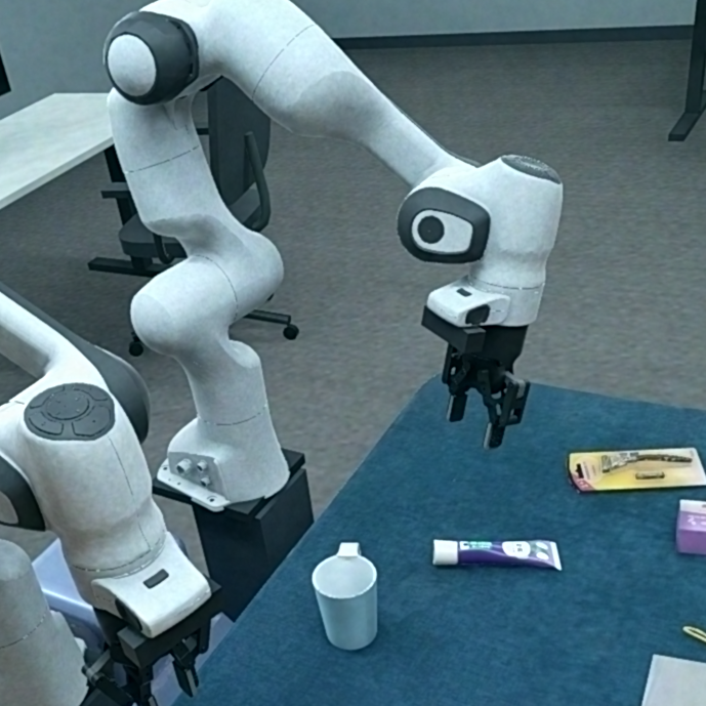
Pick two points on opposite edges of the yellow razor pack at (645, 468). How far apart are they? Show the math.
Real size ~ 18.9 cm
Endpoints: (566, 473), (701, 465)
Apparent size = sqrt((701 - 566)**2 + (473 - 465)**2) = 135 px
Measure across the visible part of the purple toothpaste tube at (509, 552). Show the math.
Real size ~ 13.8 cm
Endpoints: (457, 550), (557, 555)
Apparent size = sqrt((557 - 457)**2 + (555 - 550)**2) = 100 px
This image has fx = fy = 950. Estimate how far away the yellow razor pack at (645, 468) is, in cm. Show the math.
Distance from the camera = focal length * real size / apparent size = 950 * 18.9 / 135 = 133.0 cm
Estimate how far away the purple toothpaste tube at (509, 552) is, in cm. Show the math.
Distance from the camera = focal length * real size / apparent size = 950 * 13.8 / 100 = 131.1 cm
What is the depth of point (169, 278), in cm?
129.1
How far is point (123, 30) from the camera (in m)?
1.091
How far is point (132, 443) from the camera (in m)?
0.731
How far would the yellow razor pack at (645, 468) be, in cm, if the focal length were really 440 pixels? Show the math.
Distance from the camera = focal length * real size / apparent size = 440 * 18.9 / 135 = 61.6 cm
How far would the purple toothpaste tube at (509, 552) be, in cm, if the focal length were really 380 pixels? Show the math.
Distance from the camera = focal length * real size / apparent size = 380 * 13.8 / 100 = 52.4 cm
